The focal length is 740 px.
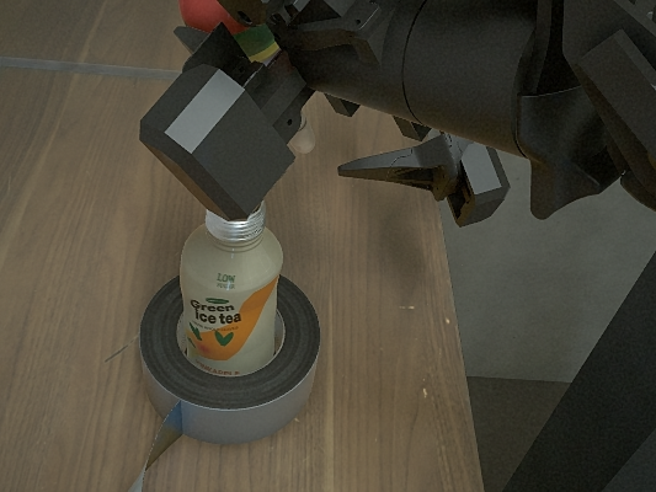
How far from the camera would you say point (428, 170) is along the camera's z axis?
52.1 cm

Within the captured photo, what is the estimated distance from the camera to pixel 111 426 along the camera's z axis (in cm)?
53.4

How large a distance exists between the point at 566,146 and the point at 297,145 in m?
0.269

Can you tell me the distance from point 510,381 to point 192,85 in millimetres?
1494

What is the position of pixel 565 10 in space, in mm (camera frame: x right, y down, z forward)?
(64, -63, 201)

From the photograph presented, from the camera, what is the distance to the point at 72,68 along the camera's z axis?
827 mm

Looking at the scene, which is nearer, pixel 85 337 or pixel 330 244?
pixel 85 337

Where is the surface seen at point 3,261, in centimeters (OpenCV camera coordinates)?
(-27.7, 1.3, 62.7)

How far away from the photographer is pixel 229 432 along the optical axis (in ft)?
1.710

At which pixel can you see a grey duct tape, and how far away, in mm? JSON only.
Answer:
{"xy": [243, 417], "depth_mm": 509}

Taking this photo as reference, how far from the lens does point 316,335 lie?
55.1 centimetres

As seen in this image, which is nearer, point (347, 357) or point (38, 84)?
point (347, 357)

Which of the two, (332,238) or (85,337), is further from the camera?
(332,238)

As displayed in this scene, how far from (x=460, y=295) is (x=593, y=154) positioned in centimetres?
123.2

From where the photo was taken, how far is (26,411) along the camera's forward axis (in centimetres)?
53.5

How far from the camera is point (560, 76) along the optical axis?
240mm

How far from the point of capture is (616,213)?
4.301 feet

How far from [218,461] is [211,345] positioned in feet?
0.289
